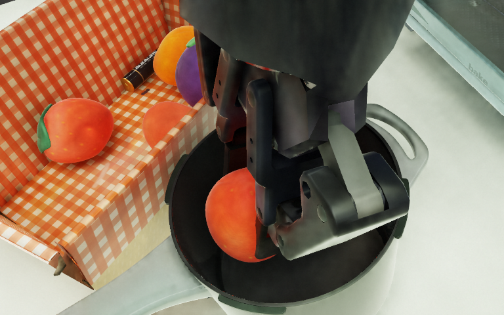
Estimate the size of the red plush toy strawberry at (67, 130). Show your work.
Real size ≈ 5.1 cm
Endpoints: (36, 130), (112, 130)
Apparent size = 112 - 36 = 76 px
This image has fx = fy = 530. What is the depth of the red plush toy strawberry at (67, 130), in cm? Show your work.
Distance from the camera = focal length × real size / apparent size = 530 × 5.1 / 76 = 35.6 cm
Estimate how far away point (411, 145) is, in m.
0.264
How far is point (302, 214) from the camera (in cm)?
17.3
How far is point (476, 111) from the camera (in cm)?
39.2
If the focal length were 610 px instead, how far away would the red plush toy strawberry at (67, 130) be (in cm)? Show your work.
Distance from the camera = focal length × real size / apparent size = 610 × 5.1 / 76 = 40.9 cm
